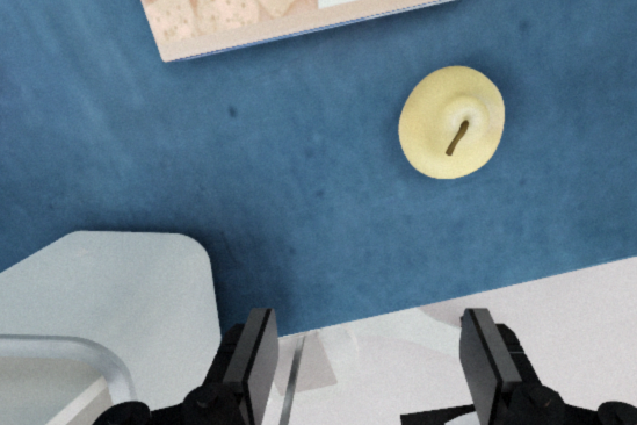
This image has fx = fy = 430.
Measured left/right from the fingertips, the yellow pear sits 4.1 cm right.
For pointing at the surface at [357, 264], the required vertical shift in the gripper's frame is down.
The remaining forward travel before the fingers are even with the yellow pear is 14.9 cm.
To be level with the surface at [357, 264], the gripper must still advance 22.3 cm.
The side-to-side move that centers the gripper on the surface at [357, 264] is 0.5 cm left.
